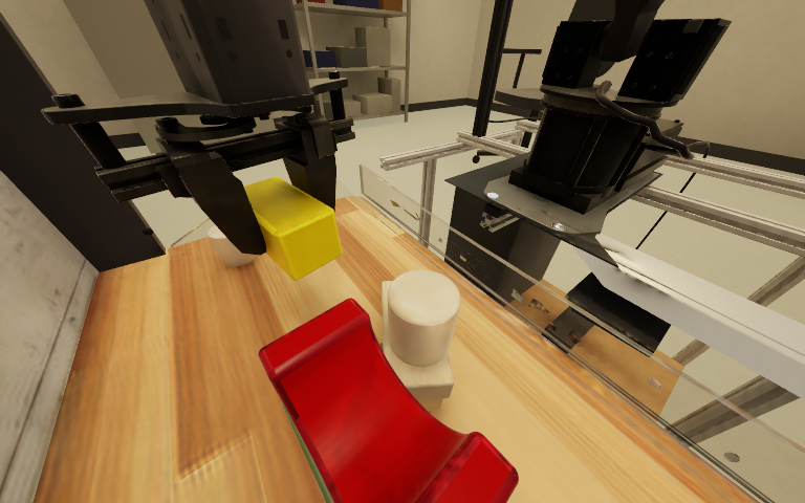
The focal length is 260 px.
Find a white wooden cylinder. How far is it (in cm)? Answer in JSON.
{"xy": [415, 312], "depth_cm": 9.2}
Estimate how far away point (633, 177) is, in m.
0.269
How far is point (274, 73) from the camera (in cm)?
7.8
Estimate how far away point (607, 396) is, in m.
0.143
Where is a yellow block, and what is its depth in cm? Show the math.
Pixel: (301, 227)
Opposite edges: (263, 235), (334, 211)
Apparent size = √((334 − 263)² + (235 − 211)²) = 75 px
Actual size ≈ 3.4 cm
Depth = focal length × actual size / apparent size = 260 × 3.4 / 75 = 11.8 cm
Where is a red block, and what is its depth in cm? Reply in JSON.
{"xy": [316, 388], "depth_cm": 7.0}
